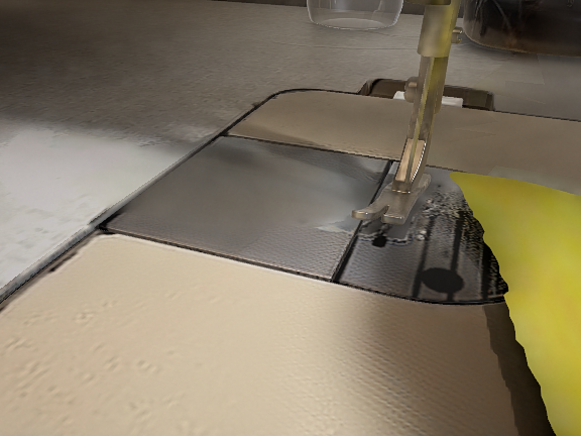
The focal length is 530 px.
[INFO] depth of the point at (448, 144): 17 centimeters
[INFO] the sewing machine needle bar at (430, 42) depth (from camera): 11 centimeters
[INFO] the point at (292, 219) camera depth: 13 centimeters
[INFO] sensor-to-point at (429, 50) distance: 11 centimeters
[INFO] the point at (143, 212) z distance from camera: 13 centimeters
